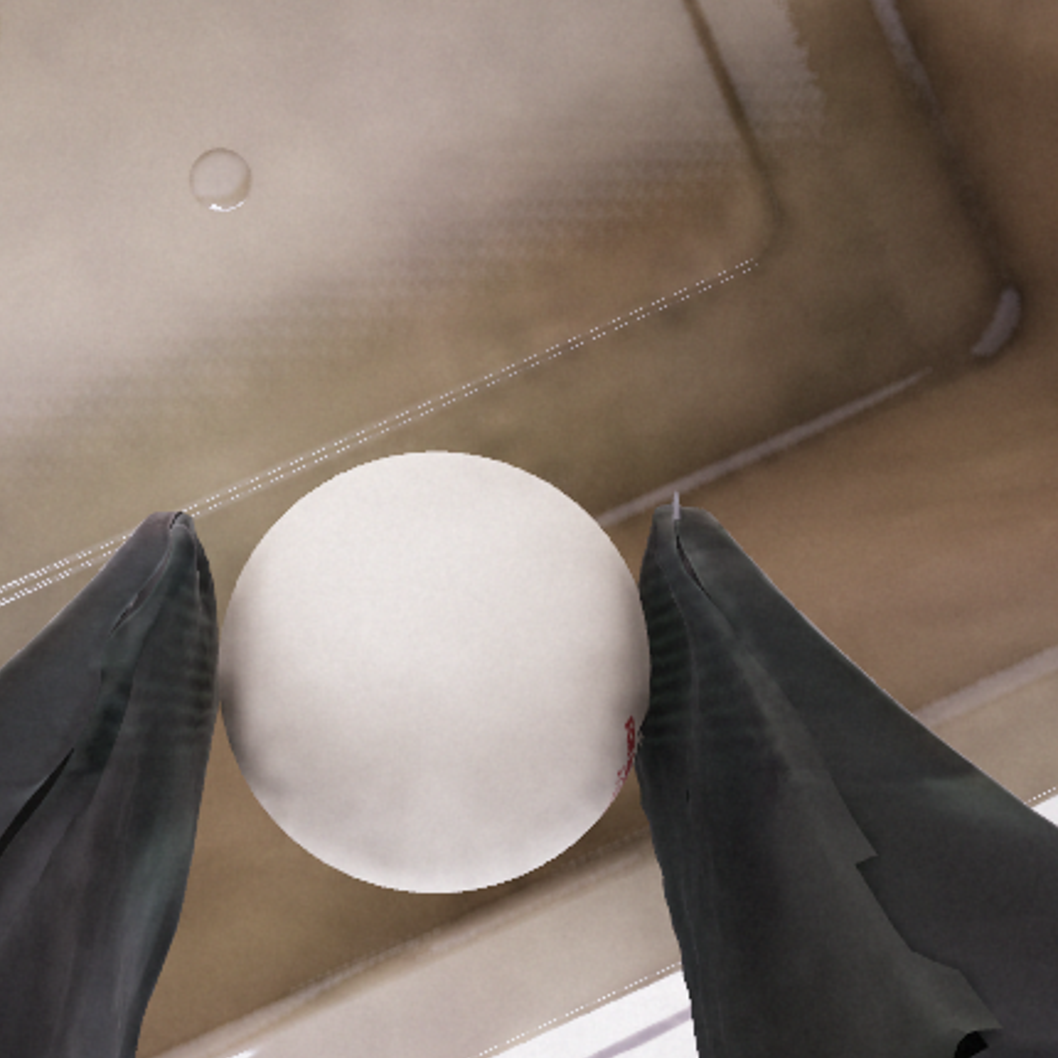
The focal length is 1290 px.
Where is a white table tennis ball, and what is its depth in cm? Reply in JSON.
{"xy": [421, 712], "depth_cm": 10.0}
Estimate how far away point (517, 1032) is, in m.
0.136
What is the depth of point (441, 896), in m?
0.141
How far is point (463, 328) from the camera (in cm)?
22.0
